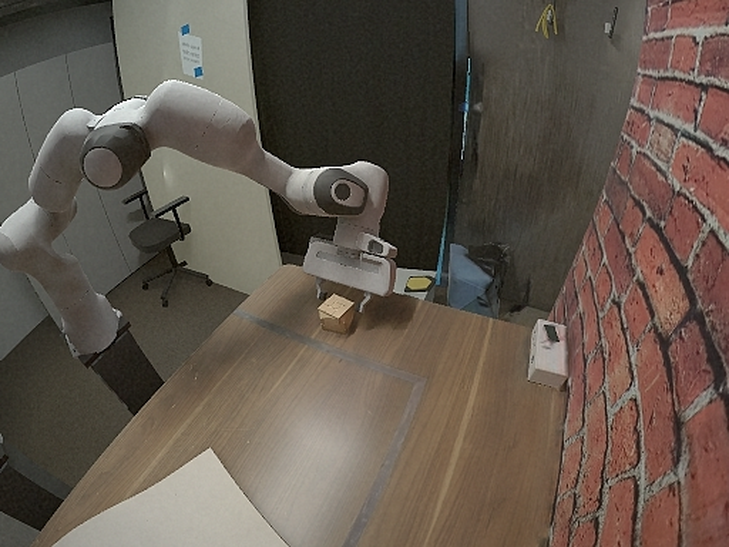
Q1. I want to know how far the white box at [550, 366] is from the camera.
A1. Close to 52.7 cm.

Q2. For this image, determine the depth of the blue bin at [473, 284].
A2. It's 158.7 cm away.

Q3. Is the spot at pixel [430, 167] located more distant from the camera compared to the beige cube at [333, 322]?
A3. Yes

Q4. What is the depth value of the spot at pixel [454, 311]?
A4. 72.6 cm.

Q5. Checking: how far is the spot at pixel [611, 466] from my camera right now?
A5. 26.4 cm.

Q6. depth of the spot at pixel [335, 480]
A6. Looks like 43.1 cm.

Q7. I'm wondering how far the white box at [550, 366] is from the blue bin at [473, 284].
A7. My estimate is 108.6 cm.

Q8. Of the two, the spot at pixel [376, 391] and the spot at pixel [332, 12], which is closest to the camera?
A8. The spot at pixel [376, 391], I think.

